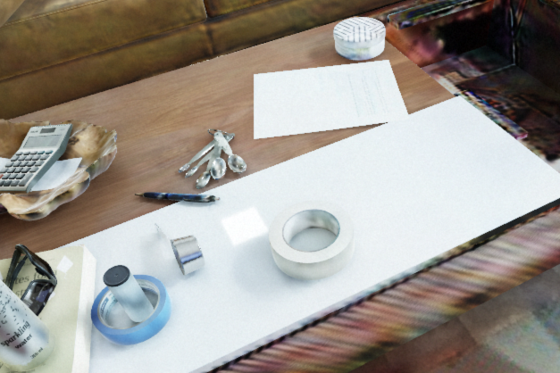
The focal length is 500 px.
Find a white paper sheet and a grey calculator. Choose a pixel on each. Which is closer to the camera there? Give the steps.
White paper sheet: at (357, 93), depth ~ 94.5 cm
Grey calculator: at (34, 158), depth ~ 79.2 cm
Compare the depths: 79.2 < 94.5
Answer: grey calculator
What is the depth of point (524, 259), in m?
0.818
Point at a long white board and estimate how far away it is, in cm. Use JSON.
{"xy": [432, 195], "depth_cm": 75.5}
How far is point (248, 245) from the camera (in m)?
0.712
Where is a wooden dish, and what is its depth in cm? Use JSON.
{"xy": [96, 153], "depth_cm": 82.0}
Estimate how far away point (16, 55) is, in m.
1.284
